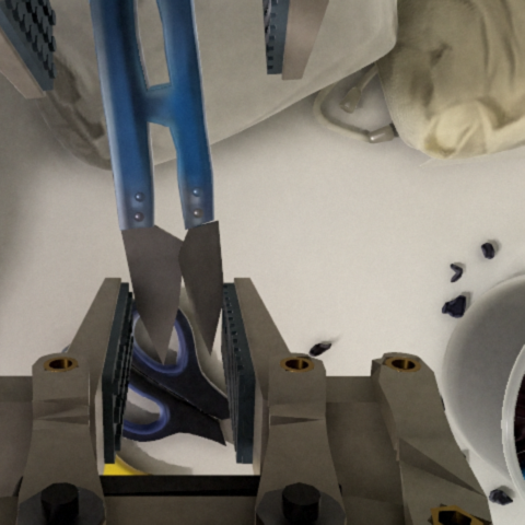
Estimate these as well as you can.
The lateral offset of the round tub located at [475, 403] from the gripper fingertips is 16 cm right.
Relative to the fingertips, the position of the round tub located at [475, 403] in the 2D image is lower.
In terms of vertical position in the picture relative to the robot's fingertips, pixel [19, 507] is further down.
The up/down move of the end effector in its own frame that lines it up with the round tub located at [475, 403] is 12 cm down.
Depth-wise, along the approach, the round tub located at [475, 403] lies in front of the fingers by 18 cm.
